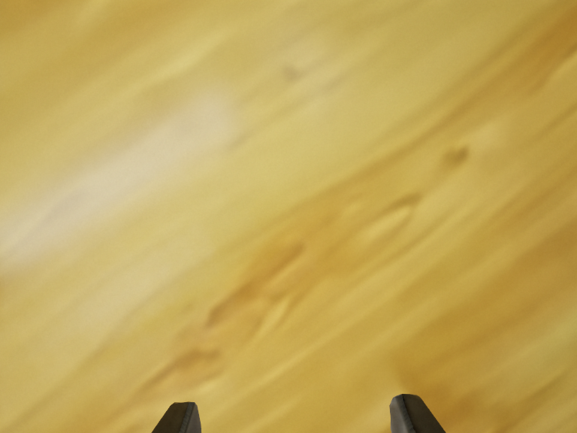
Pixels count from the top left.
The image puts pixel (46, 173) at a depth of 21.0 centimeters.
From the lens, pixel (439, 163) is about 21.4 centimeters away.
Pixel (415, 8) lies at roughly 21.3 centimeters from the camera.
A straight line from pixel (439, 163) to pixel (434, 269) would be 4.6 centimeters long.
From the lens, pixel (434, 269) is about 21.5 centimeters away.
